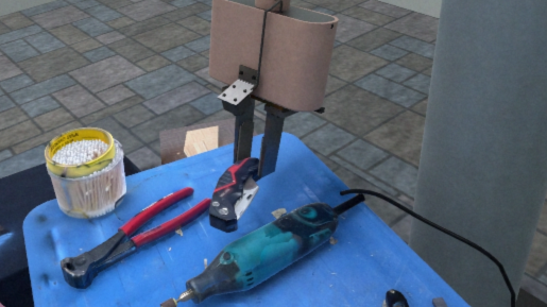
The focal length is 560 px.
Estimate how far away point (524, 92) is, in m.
0.68
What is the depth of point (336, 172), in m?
1.56
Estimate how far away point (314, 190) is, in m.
0.75
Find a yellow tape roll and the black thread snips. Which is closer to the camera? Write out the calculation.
Yellow tape roll: at (55, 145), depth ≈ 73.9 cm
Black thread snips: at (394, 297), depth ≈ 57.7 cm
Depths: 57.7 < 73.9
Closer: black thread snips
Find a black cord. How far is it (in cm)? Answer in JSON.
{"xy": [351, 191], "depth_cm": 68.1}
